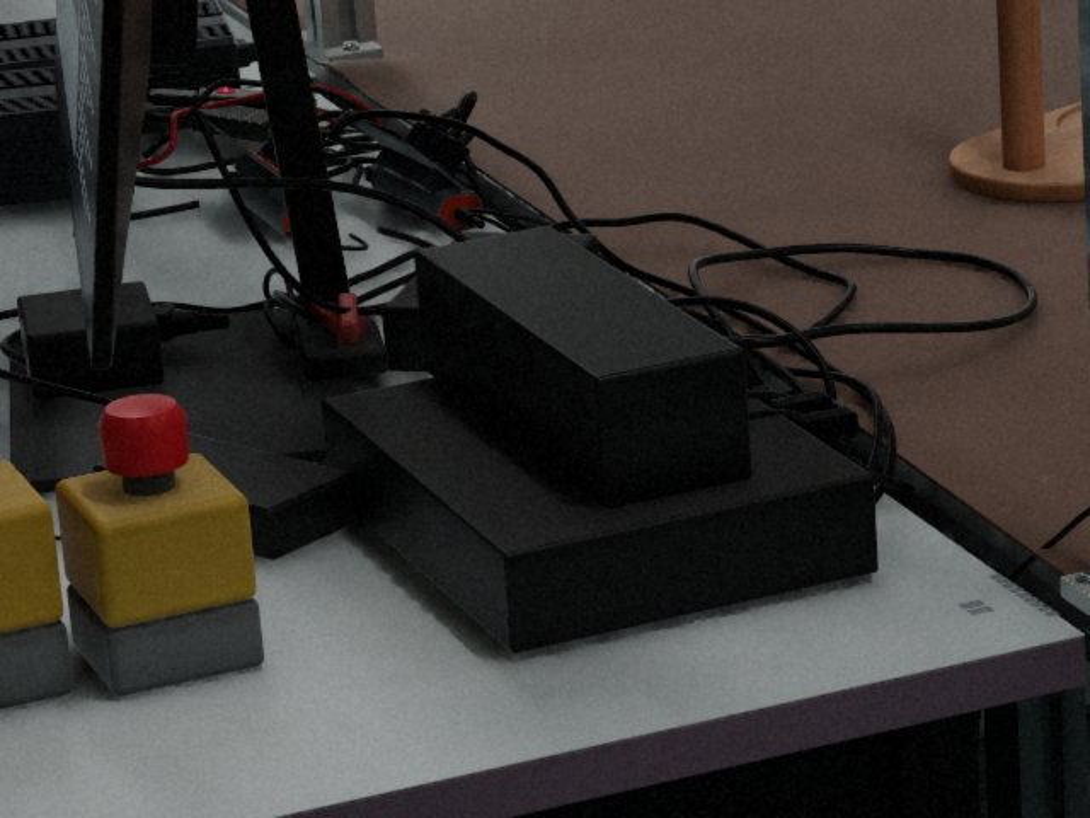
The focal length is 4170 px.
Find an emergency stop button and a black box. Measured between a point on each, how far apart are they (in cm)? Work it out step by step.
Emergency stop button: pixel (138, 580), depth: about 185.8 cm
Black box: pixel (612, 433), depth: about 189.4 cm
Offset in the image plane: about 22.2 cm
Depth offset = 189.4 - 185.8 = 3.6 cm
Straight-line distance = sqrt(offset in the image plane^2 + depth offset^2) = sqrt(22.2^2 + 3.6^2) = 22.5 cm
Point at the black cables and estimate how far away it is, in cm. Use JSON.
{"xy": [363, 142], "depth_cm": 268.0}
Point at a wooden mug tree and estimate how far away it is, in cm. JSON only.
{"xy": [1048, 140], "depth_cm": 252.3}
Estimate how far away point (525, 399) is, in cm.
197.6
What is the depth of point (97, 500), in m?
1.875
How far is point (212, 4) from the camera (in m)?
2.849
